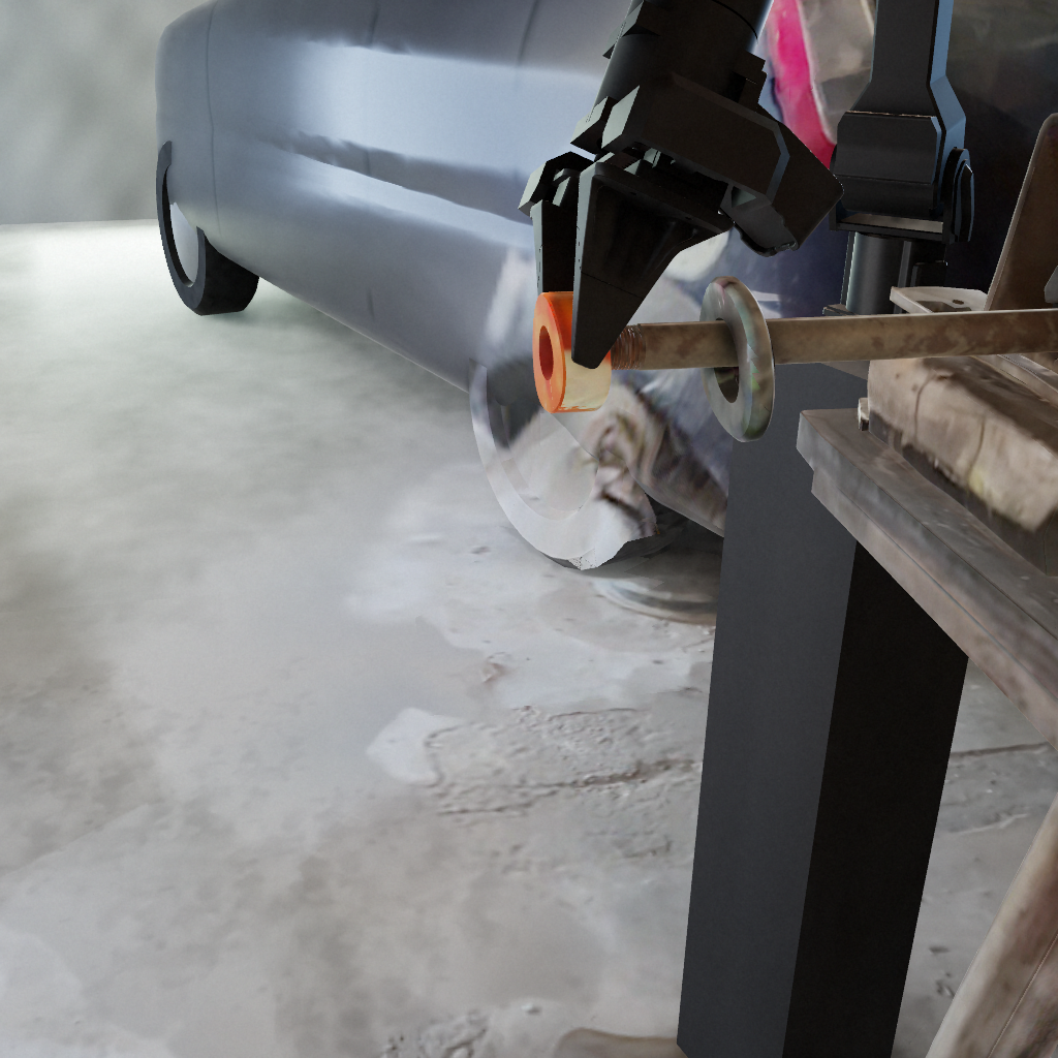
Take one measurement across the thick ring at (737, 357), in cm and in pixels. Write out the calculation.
True size ≈ 7.0 cm
Edges: (737, 278), (737, 439)
Size in pixels = 439 - 278 = 161 px
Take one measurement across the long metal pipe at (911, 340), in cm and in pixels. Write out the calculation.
True size ≈ 2.0 cm
Edges: (911, 313), (912, 358)
Size in pixels = √((912 - 911)² + (358 - 313)²) = 45 px
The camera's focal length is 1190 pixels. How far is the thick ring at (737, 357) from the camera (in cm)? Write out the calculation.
Depth = focal length · true size / size in pixels = 1190 · 7.0 / 161 = 51.7 cm
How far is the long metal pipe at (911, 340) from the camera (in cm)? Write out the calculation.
Depth = focal length · true size / size in pixels = 1190 · 2.0 / 45 = 52.9 cm
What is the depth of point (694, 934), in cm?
110.2
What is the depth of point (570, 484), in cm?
206.1
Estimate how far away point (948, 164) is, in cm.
75.9
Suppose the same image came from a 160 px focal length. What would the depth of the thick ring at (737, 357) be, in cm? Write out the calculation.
Depth = focal length · true size / size in pixels = 160 · 7.0 / 161 = 7.0 cm
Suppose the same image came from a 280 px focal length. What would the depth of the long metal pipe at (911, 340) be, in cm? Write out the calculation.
Depth = focal length · true size / size in pixels = 280 · 2.0 / 45 = 12.4 cm
